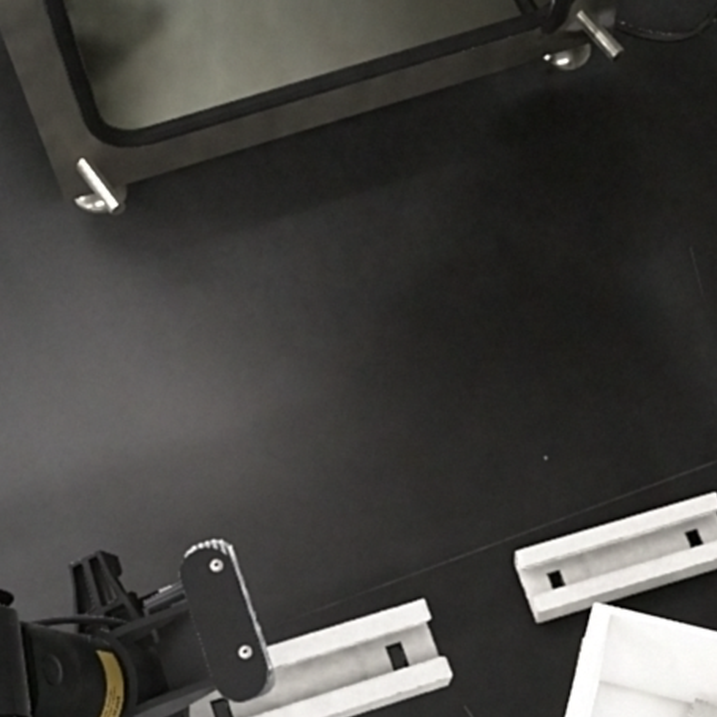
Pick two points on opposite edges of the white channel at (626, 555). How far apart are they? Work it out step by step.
Real size ≈ 5.2 cm
Edge pixels: (616, 521), (638, 591)
Size in the image = √((638 - 616)² + (591 - 521)²) = 73 px
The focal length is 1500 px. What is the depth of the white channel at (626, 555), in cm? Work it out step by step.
Depth = focal length × real size / size in the image = 1500 × 5.2 / 73 = 106.8 cm
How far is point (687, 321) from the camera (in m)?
1.143
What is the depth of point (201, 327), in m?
1.130
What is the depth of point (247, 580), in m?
1.046
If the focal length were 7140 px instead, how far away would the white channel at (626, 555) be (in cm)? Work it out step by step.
Depth = focal length × real size / size in the image = 7140 × 5.2 / 73 = 508.6 cm
